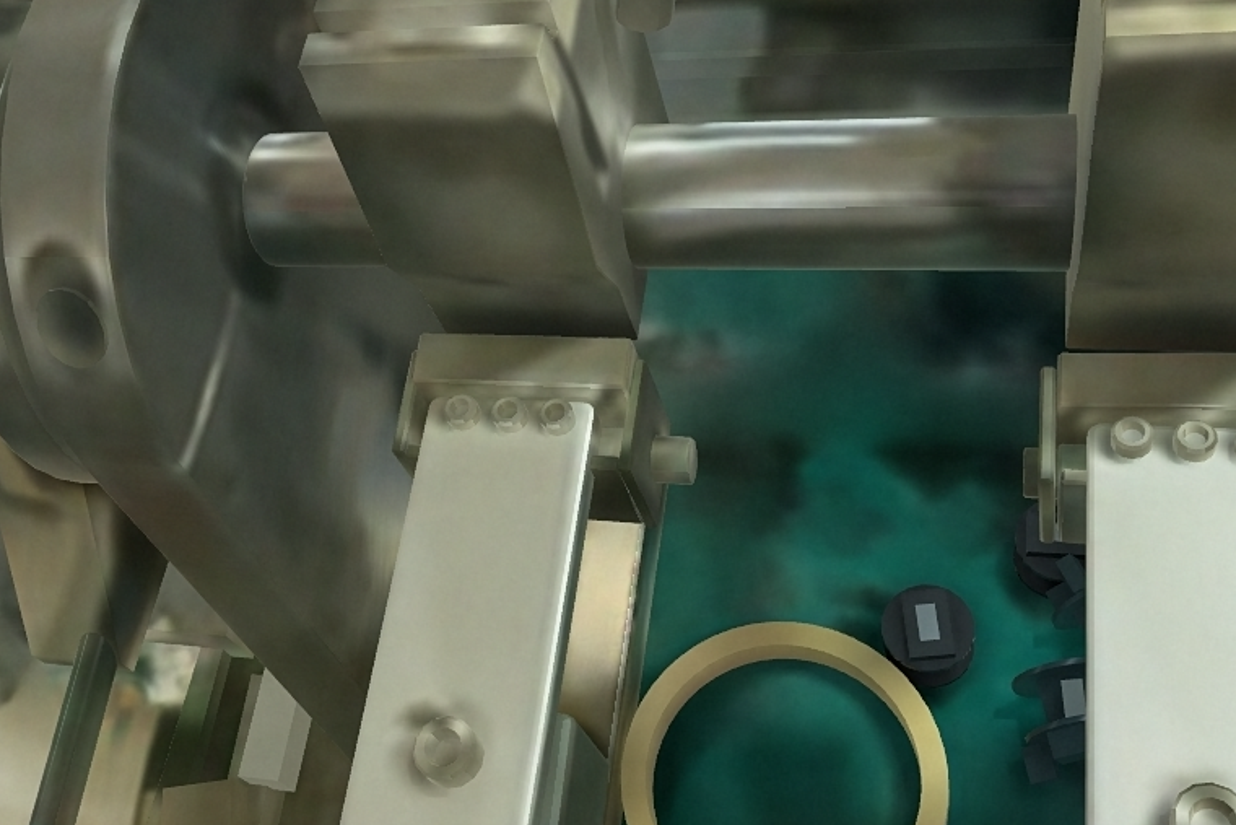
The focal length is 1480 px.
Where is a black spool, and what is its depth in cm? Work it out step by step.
Location: (934, 654)
Endpoints: (927, 584), (927, 687)
Apparent span = 687 - 584 = 103 px
Physical span ≈ 3.4 cm
Distance = focal length * physical span / apparent span = 1480 * 3.4 / 103 = 48.9 cm
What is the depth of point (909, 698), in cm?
46.7
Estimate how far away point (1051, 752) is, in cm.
44.8
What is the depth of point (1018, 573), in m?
0.490
